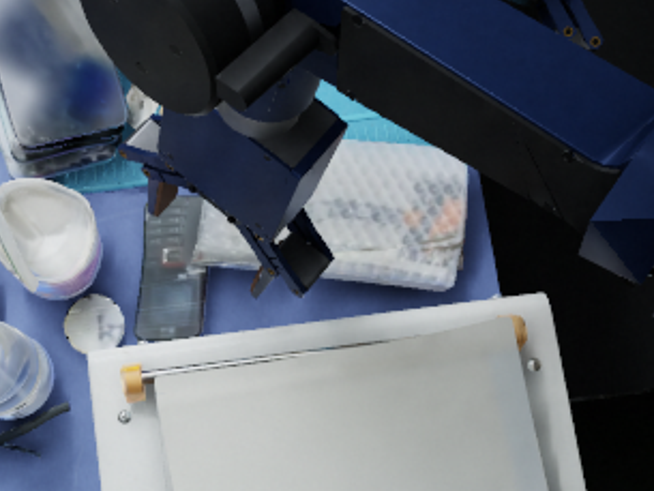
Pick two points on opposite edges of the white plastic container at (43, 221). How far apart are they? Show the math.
Actual size ≈ 9.0 cm
Edge pixels: (24, 177), (66, 297)
Size in pixels = √((66 - 24)² + (297 - 177)²) = 127 px
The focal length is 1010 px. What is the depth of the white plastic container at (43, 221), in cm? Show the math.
Distance = focal length · actual size / size in pixels = 1010 · 9.0 / 127 = 71.6 cm
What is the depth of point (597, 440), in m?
1.429
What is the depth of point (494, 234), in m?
1.095
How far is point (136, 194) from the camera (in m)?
0.733
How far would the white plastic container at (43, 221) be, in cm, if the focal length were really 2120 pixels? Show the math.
Distance = focal length · actual size / size in pixels = 2120 · 9.0 / 127 = 150.2 cm
